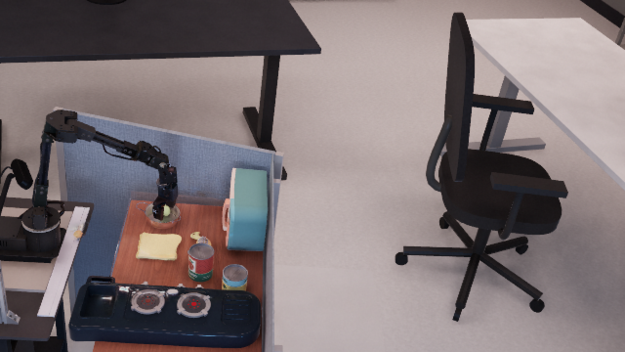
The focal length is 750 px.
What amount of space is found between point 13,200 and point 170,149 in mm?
474

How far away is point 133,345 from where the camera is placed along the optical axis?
5.822 ft

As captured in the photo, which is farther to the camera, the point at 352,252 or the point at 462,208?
the point at 352,252

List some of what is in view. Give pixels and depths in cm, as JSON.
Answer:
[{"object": "teal toy microwave", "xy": [239, 230], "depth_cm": 202.4}, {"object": "black toy stove", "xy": [187, 310], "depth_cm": 182.7}, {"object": "pale yellow slab", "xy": [164, 242], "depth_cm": 207.1}, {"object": "red tomato can", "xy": [201, 259], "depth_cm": 192.9}]

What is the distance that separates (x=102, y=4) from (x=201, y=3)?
44.5 cm

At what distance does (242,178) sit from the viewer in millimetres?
2121

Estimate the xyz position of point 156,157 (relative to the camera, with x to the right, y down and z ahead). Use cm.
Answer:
(-39.9, -4.6, 191.0)

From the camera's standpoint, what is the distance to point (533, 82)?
3.191 metres

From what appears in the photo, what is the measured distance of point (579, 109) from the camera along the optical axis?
9.979ft

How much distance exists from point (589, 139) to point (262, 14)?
5.041ft

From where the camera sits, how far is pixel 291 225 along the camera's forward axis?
3.362 meters

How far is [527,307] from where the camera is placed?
10.208 feet

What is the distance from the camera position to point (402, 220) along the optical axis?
3493 millimetres

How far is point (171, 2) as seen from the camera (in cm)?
341.0

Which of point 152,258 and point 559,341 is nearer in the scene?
point 152,258

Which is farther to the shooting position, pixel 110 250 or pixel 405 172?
pixel 405 172

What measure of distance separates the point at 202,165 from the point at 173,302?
0.517m

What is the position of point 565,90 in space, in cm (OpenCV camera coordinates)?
(107.6, -36.3, 316.7)
